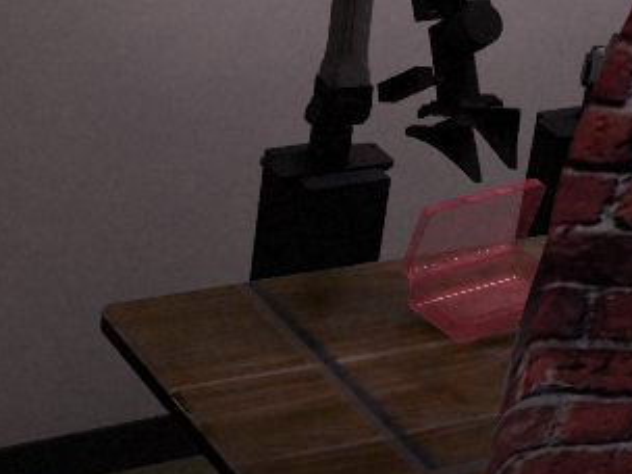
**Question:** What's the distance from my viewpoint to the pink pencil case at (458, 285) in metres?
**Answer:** 3.11 metres

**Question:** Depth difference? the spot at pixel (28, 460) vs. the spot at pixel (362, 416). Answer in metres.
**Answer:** 1.24 metres

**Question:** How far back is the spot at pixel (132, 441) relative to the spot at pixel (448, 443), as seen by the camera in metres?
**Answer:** 1.38 metres

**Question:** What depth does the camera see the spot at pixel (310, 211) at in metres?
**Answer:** 3.36 metres

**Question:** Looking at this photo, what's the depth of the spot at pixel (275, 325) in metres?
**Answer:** 2.98 metres

